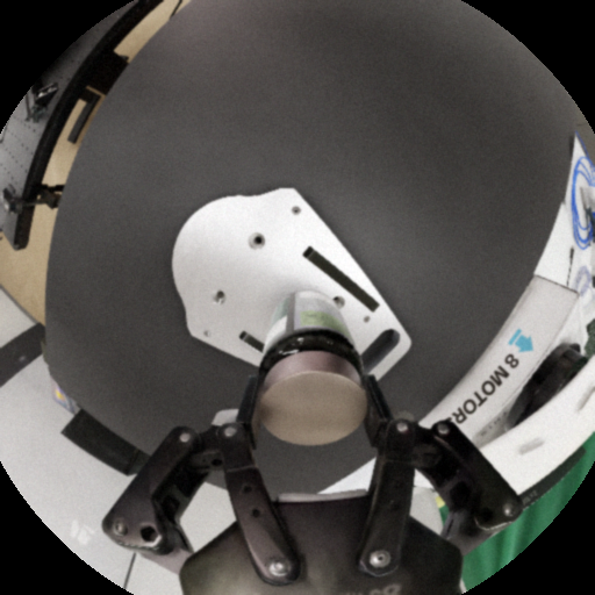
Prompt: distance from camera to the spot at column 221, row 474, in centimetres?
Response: Approx. 38.0 cm.

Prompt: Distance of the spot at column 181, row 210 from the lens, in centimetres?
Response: Approx. 22.1 cm.

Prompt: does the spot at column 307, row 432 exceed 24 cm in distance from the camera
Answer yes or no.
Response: No.

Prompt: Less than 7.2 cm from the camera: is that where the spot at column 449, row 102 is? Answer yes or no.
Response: No.

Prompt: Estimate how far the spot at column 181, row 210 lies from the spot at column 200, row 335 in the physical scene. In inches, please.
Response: Approx. 5.5 in.

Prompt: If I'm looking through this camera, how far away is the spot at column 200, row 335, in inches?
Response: Approx. 9.6 in.

